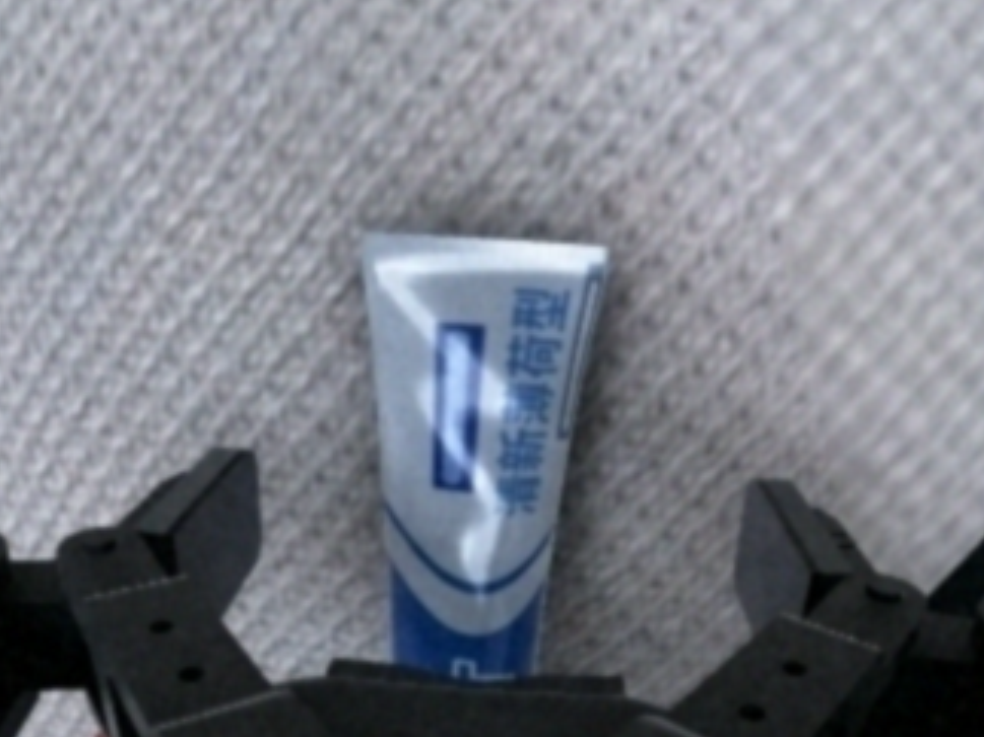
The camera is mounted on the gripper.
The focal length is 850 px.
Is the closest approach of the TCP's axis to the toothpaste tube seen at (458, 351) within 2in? yes
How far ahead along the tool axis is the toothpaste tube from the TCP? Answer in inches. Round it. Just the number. 1
